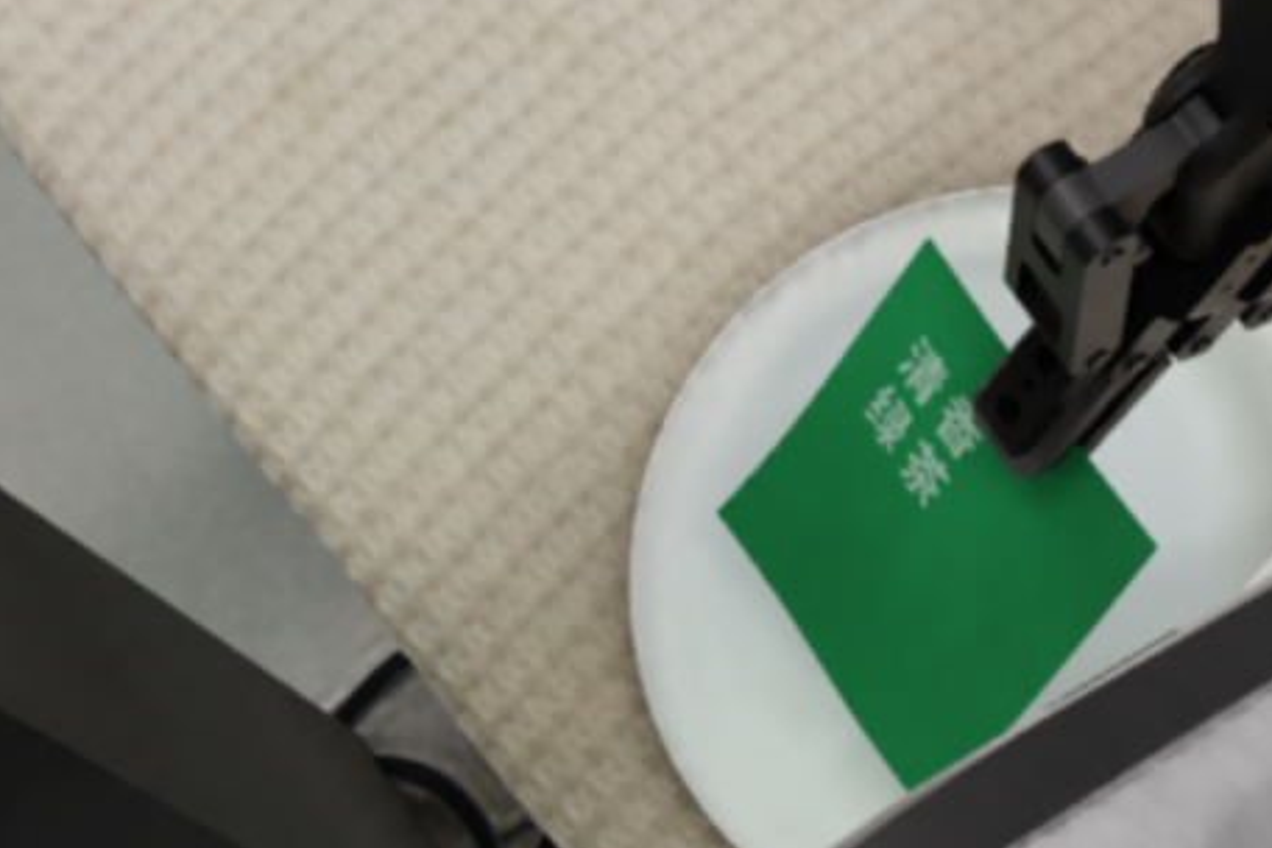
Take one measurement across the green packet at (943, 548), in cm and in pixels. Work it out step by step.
True size: about 8.4 cm
Endpoints: (822, 385), (1046, 687)
Apparent size = sqrt((1046 - 822)^2 + (687 - 385)^2) = 376 px
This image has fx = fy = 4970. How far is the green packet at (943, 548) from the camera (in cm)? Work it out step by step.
Distance = focal length * true size / apparent size = 4970 * 8.4 / 376 = 111.0 cm
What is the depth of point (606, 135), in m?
1.15
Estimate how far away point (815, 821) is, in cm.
108.9
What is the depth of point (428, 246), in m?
1.15
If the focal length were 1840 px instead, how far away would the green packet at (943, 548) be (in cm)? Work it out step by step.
Distance = focal length * true size / apparent size = 1840 * 8.4 / 376 = 41.1 cm
